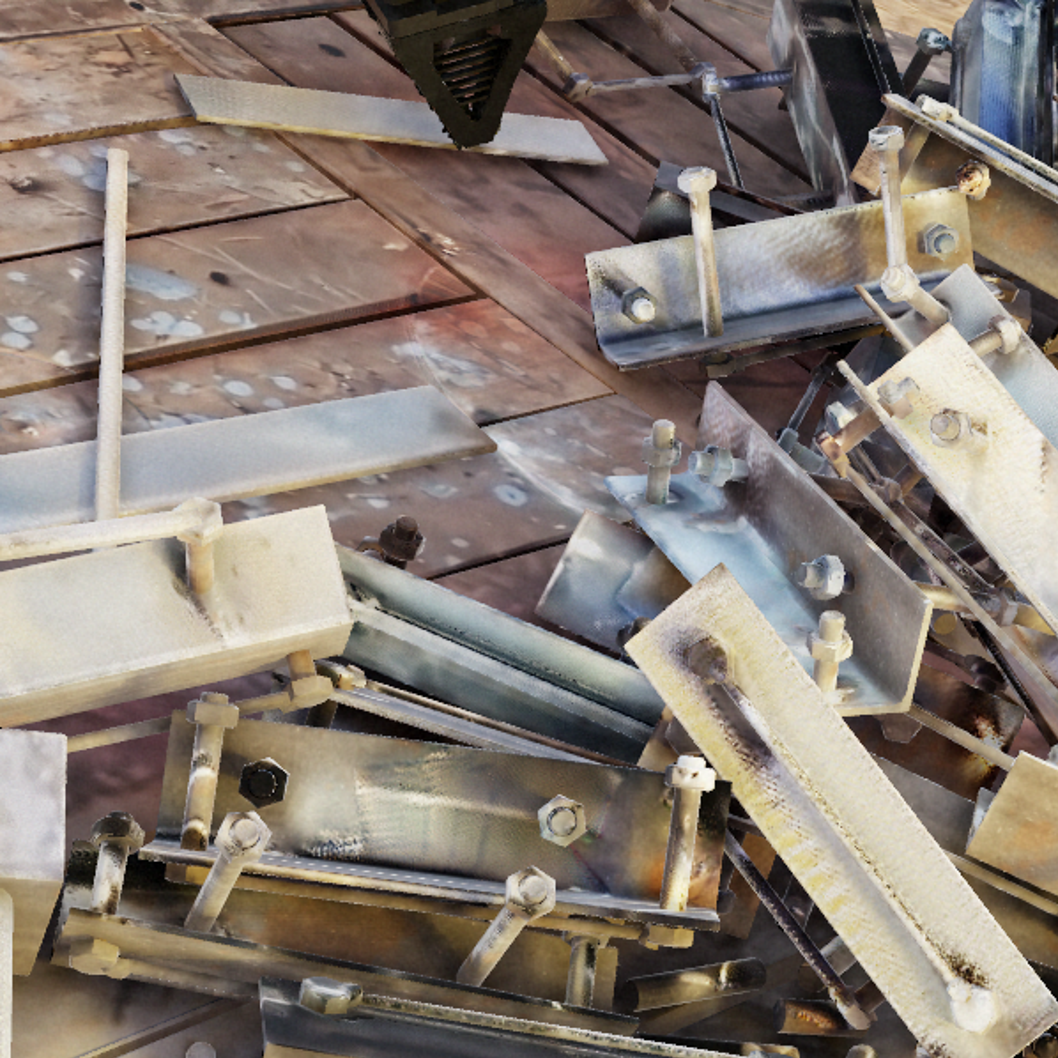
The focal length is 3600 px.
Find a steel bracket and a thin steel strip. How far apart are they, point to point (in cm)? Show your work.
Steel bracket: at (487, 800), depth ~ 106.6 cm
Thin steel strip: at (397, 122), depth ~ 154.1 cm
Difference in the image plane ~ 27.5 cm
Depth difference = 154.1 - 106.6 = 47.5 cm
Total distance = sqrt(difference in the image plane**2 + depth difference**2) = sqrt(27.5**2 + 47.5**2) = 54.9 cm
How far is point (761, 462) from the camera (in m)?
1.230
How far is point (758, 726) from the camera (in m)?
1.068
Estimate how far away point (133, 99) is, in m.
1.485
